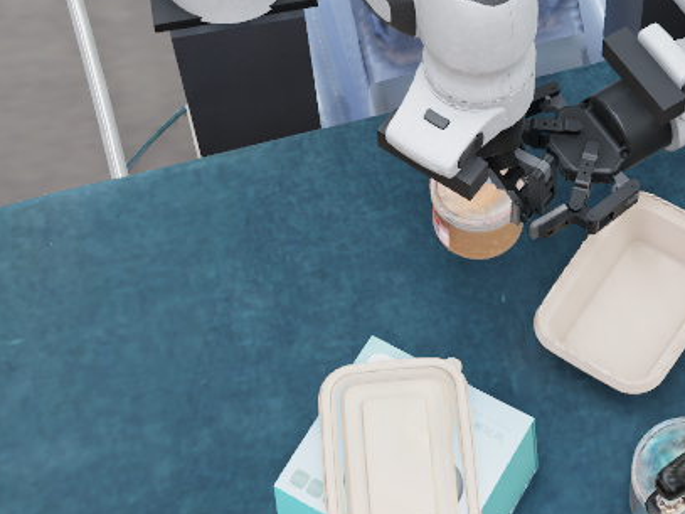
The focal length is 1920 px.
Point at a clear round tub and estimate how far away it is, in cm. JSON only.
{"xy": [505, 236], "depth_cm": 168.1}
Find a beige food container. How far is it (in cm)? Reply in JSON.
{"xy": [588, 321], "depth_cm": 178.6}
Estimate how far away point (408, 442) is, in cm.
162.3
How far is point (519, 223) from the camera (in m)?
1.660
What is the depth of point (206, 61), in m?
2.022
